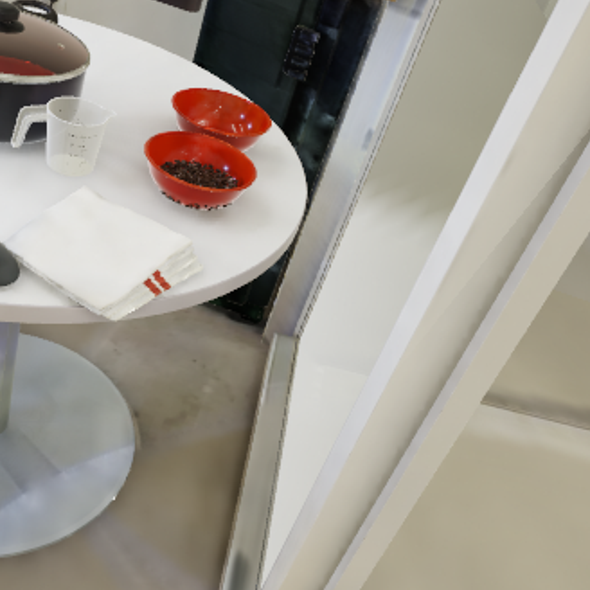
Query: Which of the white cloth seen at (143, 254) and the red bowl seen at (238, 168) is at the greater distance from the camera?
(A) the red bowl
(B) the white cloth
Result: A
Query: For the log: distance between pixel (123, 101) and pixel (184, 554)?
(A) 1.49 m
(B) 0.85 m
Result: B
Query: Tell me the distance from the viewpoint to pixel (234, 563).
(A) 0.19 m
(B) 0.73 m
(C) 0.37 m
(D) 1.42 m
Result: D
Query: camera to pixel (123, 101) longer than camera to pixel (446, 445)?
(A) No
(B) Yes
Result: B
